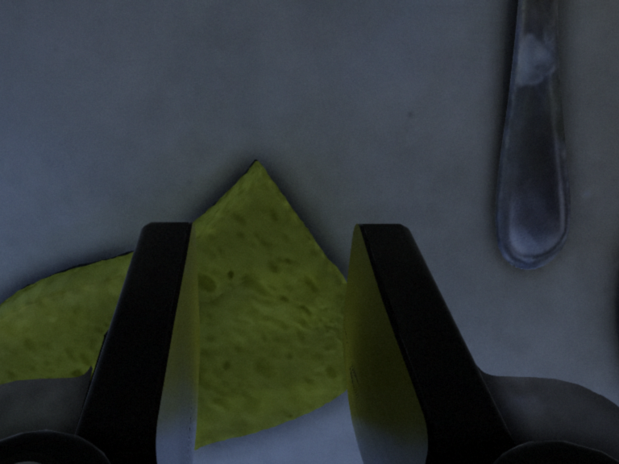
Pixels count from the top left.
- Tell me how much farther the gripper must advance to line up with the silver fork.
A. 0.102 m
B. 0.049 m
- A
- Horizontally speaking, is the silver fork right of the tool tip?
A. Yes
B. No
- A
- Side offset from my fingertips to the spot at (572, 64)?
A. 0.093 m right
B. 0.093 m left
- A
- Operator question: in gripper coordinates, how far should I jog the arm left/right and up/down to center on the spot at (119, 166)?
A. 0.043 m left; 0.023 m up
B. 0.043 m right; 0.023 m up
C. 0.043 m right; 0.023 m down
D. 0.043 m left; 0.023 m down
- D
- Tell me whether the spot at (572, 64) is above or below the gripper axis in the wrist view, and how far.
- 0.004 m up
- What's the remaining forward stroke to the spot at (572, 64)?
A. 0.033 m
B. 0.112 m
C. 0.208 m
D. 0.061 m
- B
